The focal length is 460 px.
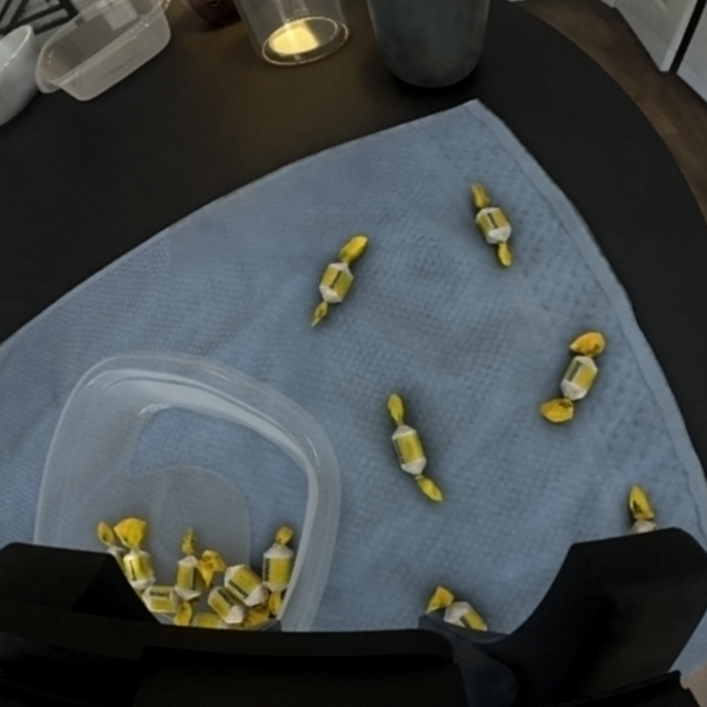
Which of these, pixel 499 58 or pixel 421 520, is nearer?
pixel 421 520

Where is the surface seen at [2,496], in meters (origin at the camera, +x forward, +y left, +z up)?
(0.272, 0.276, -0.103)

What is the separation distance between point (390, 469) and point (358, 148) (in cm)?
21.5

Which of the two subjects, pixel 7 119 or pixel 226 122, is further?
pixel 7 119

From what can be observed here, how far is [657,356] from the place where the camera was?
23.2 centimetres

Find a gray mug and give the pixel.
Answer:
[435, 6]

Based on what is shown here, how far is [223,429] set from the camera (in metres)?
0.256

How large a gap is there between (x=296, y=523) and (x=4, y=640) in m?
0.208

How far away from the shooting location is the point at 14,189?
388mm

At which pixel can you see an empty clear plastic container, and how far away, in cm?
(99,34), 42.9 cm

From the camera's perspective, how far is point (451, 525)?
22.2 cm

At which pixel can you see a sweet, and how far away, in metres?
[237, 577], 0.217 metres

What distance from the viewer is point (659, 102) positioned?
1158 millimetres

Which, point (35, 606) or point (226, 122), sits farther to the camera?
point (226, 122)

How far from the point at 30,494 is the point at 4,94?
485 millimetres

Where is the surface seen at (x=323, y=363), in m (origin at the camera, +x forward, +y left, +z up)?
(0.261, 0.017, -0.006)

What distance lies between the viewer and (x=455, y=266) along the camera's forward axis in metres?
0.259

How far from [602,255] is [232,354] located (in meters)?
0.234

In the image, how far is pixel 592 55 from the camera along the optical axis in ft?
4.105

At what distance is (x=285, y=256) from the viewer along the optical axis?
0.910 ft
